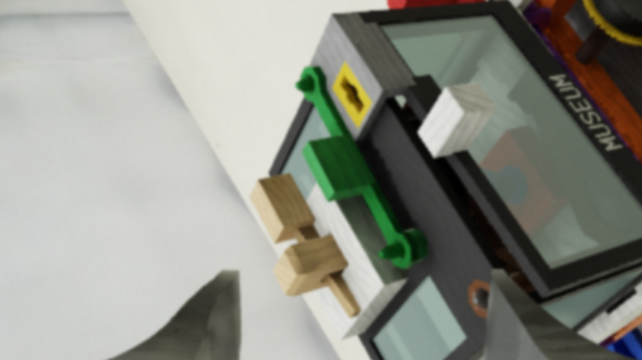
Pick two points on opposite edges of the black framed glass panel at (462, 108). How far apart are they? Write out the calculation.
True span ≈ 14.9 cm
Edge pixels: (382, 9), (597, 277)
Apparent span = √((597 - 382)² + (277 - 9)²) = 344 px
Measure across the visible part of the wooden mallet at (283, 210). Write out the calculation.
True span ≈ 2.2 cm
Edge pixels: (263, 221), (304, 200)
Apparent span = √((304 - 263)² + (221 - 200)²) = 46 px
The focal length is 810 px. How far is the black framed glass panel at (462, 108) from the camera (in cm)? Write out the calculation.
Depth = focal length · true span / apparent span = 810 · 14.9 / 344 = 35.1 cm
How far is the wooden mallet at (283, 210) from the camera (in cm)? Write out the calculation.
Depth = focal length · true span / apparent span = 810 · 2.2 / 46 = 38.7 cm
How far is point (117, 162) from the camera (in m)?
0.88
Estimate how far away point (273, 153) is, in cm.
82.6
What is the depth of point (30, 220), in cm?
80.0
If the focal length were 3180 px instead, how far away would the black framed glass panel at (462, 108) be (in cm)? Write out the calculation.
Depth = focal length · true span / apparent span = 3180 · 14.9 / 344 = 137.7 cm
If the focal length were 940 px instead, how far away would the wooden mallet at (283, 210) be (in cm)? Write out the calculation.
Depth = focal length · true span / apparent span = 940 · 2.2 / 46 = 45.0 cm
